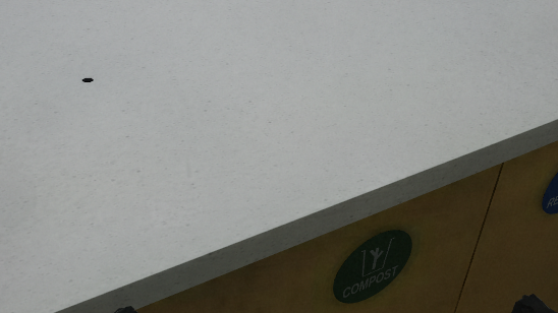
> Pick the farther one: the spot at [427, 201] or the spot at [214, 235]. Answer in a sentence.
Between the spot at [214, 235] and the spot at [427, 201], the one that lies farther from the camera is the spot at [427, 201].
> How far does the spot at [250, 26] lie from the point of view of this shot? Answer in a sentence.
Along the camera's viewing axis, the spot at [250, 26] is 87.5 cm out.
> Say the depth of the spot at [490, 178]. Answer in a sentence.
The spot at [490, 178] is at a depth of 81.7 cm.
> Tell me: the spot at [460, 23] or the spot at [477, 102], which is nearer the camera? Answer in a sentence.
Between the spot at [477, 102] and the spot at [460, 23], the nearer to the camera turns out to be the spot at [477, 102].
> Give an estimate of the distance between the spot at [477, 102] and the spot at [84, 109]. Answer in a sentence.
A string stretched from the spot at [477, 102] to the spot at [84, 109] would measure 39.7 cm.
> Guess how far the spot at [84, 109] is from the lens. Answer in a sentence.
The range from the camera to the spot at [84, 109] is 73.7 cm.
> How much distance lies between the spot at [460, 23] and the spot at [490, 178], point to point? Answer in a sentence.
The spot at [490, 178] lies at a distance from the spot at [460, 23] of about 20.4 cm.
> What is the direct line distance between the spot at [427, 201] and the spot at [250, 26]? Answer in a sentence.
The distance of the spot at [427, 201] from the spot at [250, 26] is about 28.7 cm.
